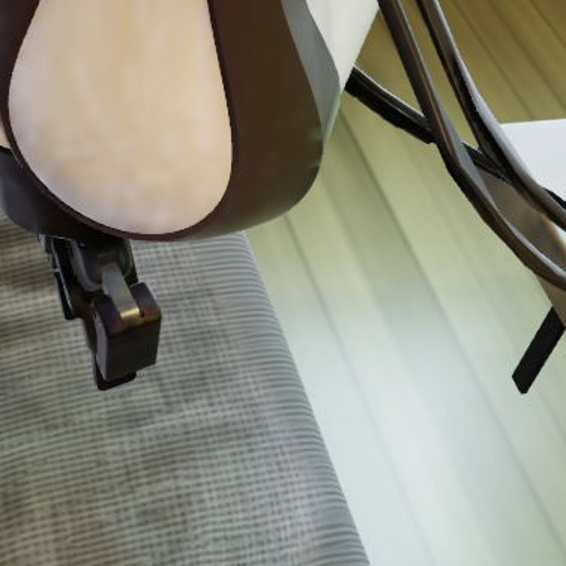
Checking: how far is the spot at x=542, y=337 from my camera right now in inches? Round it. Answer: 29
Give me the depth of the spot at x=293, y=129. [inches] Round it. Answer: 10
Measure the spot at x=542, y=337 to the spot at x=222, y=18, straight line. [inches] Round it. Answer: 21
Which one is closer to the lens, the spot at x=65, y=63 or the spot at x=491, y=167, in this image? Answer: spot at x=65, y=63
Find the distance between the spot at x=191, y=5 and the camera. [inches] Round it. Answer: 10
Give the depth of the spot at x=532, y=180 relative to the camera. [inches] Round it. Answer: 10
How much distance lies between the spot at x=293, y=129 and the spot at x=532, y=180, point to point in inches? Round it. Answer: 2
please estimate depth for the spot at x=222, y=18
[inches] Round it. Answer: 10
